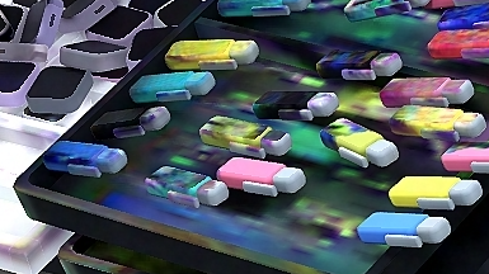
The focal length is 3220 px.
Going straight from the rounded square block at [64, 88] to the black capped stick at [104, 126] covers 0.6 feet.
The black capped stick at [104, 126] has a depth from the camera of 8.2 feet.
